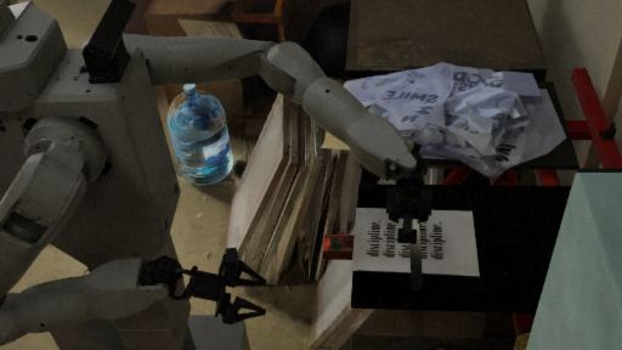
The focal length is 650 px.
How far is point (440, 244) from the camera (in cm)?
160.2
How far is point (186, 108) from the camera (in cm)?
289.4
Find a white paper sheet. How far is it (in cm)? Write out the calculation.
Location: (458, 253)
Edges: (420, 245), (475, 241)
Apparent span = sqrt((475 - 420)^2 + (245 - 241)^2) = 55 px
Real span: about 13.5 cm
Depth = focal length * real span / apparent span = 650 * 13.5 / 55 = 159.5 cm
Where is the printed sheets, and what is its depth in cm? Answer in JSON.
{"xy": [479, 134], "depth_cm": 180.2}
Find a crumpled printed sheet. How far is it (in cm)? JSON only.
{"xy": [497, 100], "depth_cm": 193.3}
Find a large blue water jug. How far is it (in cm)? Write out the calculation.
Location: (207, 141)
Edges: (171, 140), (227, 126)
Apparent span = sqrt((227 - 171)^2 + (140 - 126)^2) = 58 px
Real span: about 26.2 cm
Depth = focal length * real span / apparent span = 650 * 26.2 / 58 = 293.6 cm
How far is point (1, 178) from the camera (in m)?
1.39
